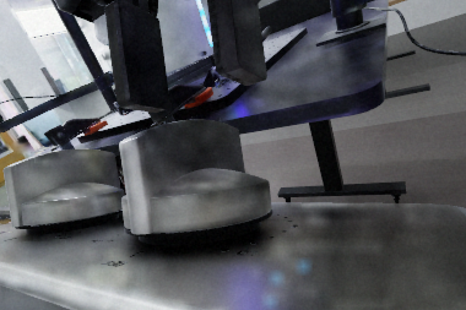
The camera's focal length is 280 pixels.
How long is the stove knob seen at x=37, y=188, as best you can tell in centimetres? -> 5.2cm
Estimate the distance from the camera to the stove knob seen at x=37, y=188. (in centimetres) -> 12.8cm
